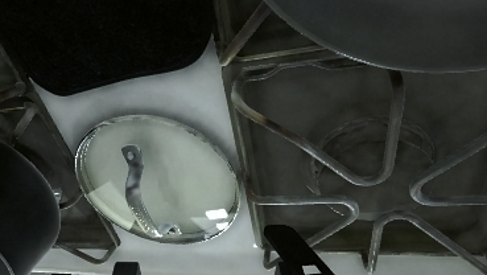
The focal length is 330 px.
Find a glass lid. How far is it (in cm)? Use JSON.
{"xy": [135, 183], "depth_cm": 28.7}
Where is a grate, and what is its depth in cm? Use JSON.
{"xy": [455, 157], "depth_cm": 21.8}
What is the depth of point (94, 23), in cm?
23.6
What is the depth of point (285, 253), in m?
0.074
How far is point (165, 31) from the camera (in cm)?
22.4
